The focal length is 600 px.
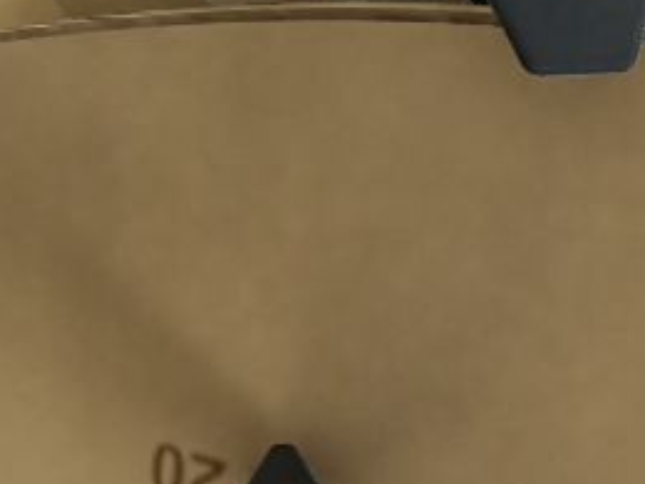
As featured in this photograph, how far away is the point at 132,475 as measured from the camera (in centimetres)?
12.6

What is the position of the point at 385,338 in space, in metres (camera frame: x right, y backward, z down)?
(0.012, -0.111, 0.018)

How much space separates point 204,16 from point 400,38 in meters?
0.05

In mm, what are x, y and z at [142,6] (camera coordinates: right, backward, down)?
(-69, -214, -92)

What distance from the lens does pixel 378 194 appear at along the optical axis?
113 millimetres

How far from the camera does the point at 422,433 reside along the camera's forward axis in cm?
10.7

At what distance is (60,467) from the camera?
5.24 inches

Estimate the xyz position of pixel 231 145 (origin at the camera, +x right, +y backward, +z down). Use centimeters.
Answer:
(-1.9, -12.4, -2.0)

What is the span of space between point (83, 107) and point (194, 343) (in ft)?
0.21

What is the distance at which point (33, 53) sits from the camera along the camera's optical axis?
0.476 ft

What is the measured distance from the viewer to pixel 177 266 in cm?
12.6

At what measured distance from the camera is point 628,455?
0.10m

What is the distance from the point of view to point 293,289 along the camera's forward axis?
0.12 metres

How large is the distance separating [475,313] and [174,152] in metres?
0.07

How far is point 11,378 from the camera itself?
0.459 ft
